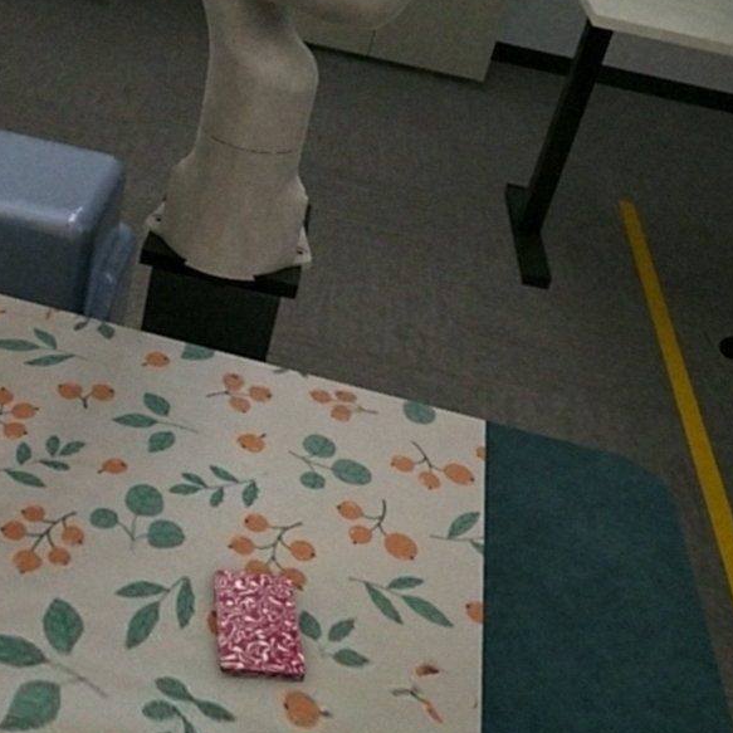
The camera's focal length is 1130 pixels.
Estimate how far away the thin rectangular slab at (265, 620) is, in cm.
81.5
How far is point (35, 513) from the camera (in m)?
0.844
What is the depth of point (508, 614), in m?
0.844
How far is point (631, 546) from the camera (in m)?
0.939
